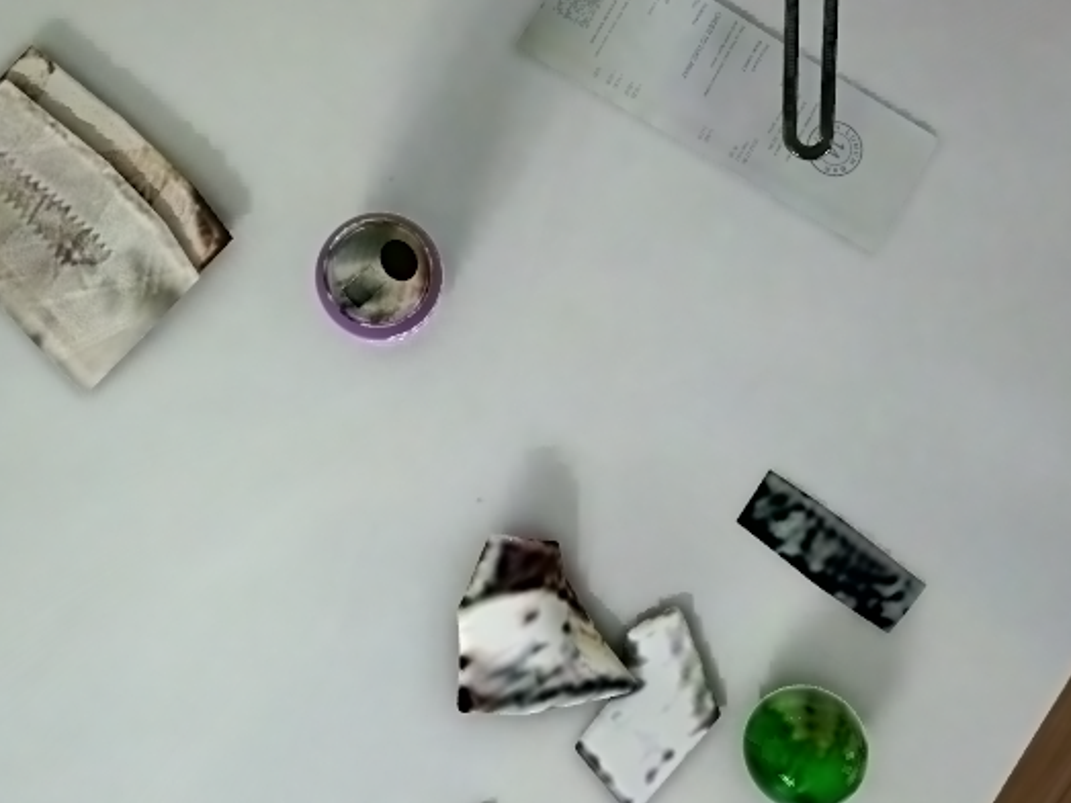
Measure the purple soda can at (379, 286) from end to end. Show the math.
Physical size: about 6.9 cm
Edge pixels: (379, 210), (379, 345)
Apparent size = 345 - 210 = 135 px
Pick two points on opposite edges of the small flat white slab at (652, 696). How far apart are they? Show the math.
Physical size: about 9.0 cm
Edge pixels: (591, 768), (695, 647)
Apparent size = sqrt((695 - 591)^2 + (768 - 647)^2) = 160 px
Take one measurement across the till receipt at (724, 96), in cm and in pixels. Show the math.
Physical size: about 8.3 cm
Edge pixels: (694, 149), (763, 31)
Apparent size = sqrt((763 - 694)^2 + (149 - 31)^2) = 137 px
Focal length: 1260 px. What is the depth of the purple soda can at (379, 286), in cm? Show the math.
Depth = focal length * physical size / apparent size = 1260 * 6.9 / 135 = 64.4 cm
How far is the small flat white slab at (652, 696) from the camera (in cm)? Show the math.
Depth = focal length * physical size / apparent size = 1260 * 9.0 / 160 = 70.9 cm
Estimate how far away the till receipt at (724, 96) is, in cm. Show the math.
Depth = focal length * physical size / apparent size = 1260 * 8.3 / 137 = 76.3 cm
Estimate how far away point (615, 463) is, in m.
0.73
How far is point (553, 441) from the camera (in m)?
0.73
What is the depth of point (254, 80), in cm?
75.2
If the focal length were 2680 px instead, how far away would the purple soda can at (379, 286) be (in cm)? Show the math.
Depth = focal length * physical size / apparent size = 2680 * 6.9 / 135 = 137.0 cm
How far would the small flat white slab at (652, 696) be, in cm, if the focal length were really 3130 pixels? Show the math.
Depth = focal length * physical size / apparent size = 3130 * 9.0 / 160 = 176.1 cm
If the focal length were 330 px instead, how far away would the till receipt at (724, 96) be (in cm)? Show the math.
Depth = focal length * physical size / apparent size = 330 * 8.3 / 137 = 20.0 cm
